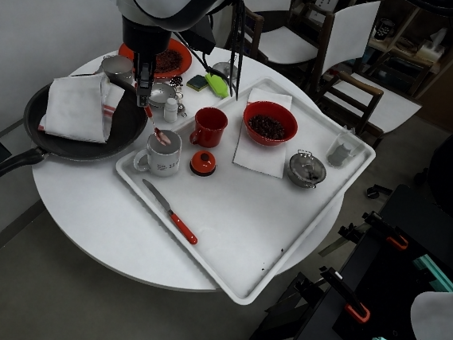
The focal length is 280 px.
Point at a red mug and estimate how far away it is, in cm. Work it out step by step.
Position in the image: (208, 136)
Endpoints: (204, 147), (214, 107)
Span in the image = √((214 − 204)² + (147 − 107)²) = 41 px
Actual span ≈ 11.5 cm
Depth = focal length × actual span / span in the image = 280 × 11.5 / 41 = 78.5 cm
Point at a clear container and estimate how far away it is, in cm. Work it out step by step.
Position in the image: (333, 154)
Endpoints: (327, 161), (357, 136)
Span in the image = √((357 − 327)² + (161 − 136)²) = 39 px
Actual span ≈ 10.7 cm
Depth = focal length × actual span / span in the image = 280 × 10.7 / 39 = 76.8 cm
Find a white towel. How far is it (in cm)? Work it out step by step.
Position in the image: (93, 109)
Endpoints: (48, 95), (112, 114)
Span in the image = √((112 − 48)² + (114 − 95)²) = 67 px
Actual span ≈ 17.1 cm
Depth = focal length × actual span / span in the image = 280 × 17.1 / 67 = 71.5 cm
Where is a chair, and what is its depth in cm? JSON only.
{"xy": [337, 39], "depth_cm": 154.1}
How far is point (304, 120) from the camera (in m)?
0.94
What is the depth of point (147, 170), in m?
0.74
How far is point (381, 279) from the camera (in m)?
0.58
